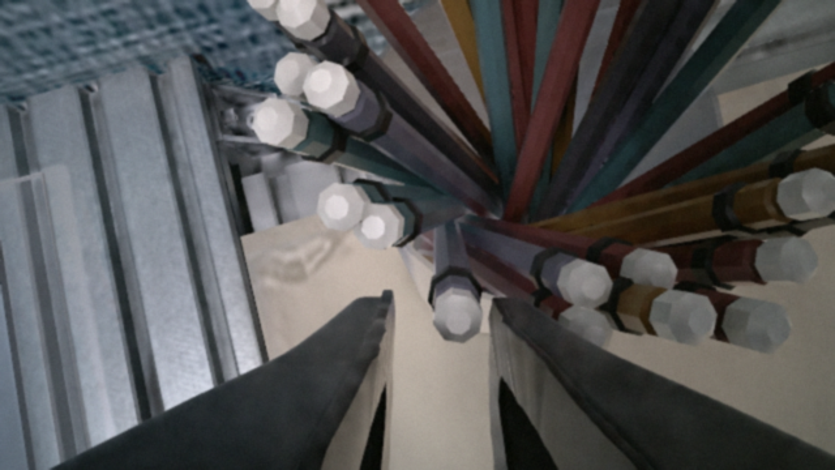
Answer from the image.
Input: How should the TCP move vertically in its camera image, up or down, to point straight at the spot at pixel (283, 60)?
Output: up
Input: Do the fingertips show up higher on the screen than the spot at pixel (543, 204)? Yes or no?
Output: no
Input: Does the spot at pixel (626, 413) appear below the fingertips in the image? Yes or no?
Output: yes
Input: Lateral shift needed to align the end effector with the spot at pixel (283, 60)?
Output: left: 24 millimetres
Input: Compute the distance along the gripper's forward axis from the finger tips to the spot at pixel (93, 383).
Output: 120 millimetres
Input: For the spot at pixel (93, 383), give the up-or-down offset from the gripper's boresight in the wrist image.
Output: down: 101 millimetres
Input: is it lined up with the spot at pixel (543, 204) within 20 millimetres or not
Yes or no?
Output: no
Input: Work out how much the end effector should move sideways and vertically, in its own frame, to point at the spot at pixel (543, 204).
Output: right: 33 millimetres; down: 18 millimetres
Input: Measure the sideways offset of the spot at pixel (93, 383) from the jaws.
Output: left: 126 millimetres
